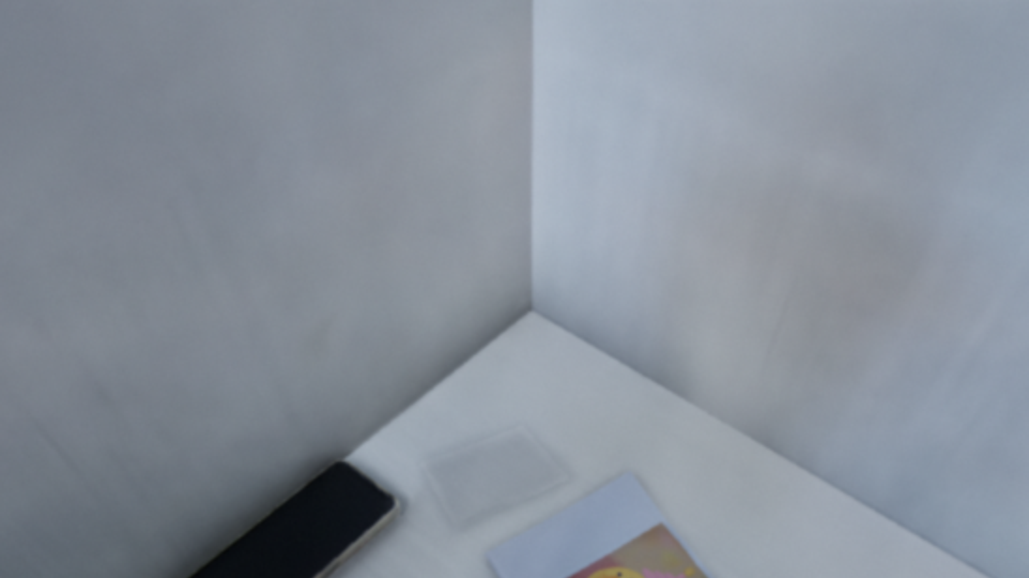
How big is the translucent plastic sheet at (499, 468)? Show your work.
True span ≈ 10.5 cm
Edges: (438, 497), (543, 448)
Apparent span = sqrt((543 - 438)^2 + (497 - 448)^2) = 116 px
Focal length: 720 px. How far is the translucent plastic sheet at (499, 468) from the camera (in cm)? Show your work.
Depth = focal length * true span / apparent span = 720 * 10.5 / 116 = 65.2 cm
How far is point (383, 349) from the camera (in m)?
0.618
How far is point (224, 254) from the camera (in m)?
0.445
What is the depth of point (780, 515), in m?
0.643
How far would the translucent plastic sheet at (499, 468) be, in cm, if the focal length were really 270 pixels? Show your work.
Depth = focal length * true span / apparent span = 270 * 10.5 / 116 = 24.4 cm
